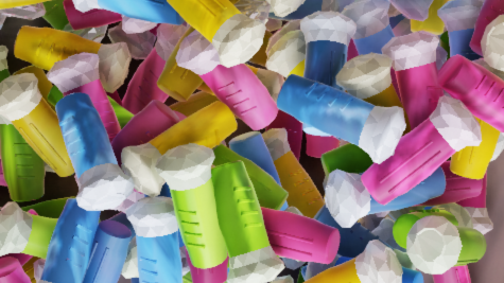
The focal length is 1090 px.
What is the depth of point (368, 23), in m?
0.506
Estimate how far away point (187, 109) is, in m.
0.564
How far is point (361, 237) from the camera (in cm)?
52.8
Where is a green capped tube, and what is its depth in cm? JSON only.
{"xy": [241, 199], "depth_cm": 48.1}
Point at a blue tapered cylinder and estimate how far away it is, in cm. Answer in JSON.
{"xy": [302, 99], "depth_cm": 46.9}
